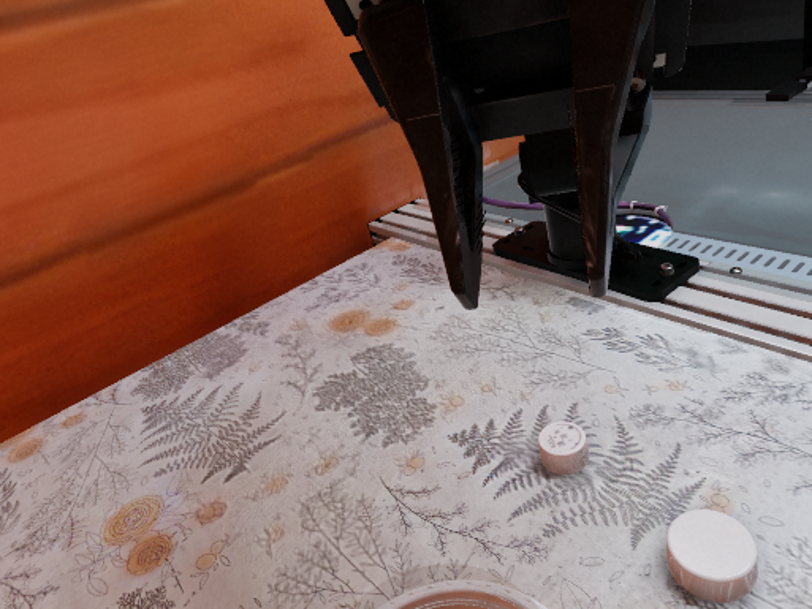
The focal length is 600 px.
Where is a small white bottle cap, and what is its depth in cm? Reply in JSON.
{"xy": [572, 454], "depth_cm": 34.4}
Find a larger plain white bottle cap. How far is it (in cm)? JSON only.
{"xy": [719, 552], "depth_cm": 27.2}
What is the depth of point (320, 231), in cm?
74.2
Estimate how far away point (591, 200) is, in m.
0.138
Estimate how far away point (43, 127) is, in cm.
54.1
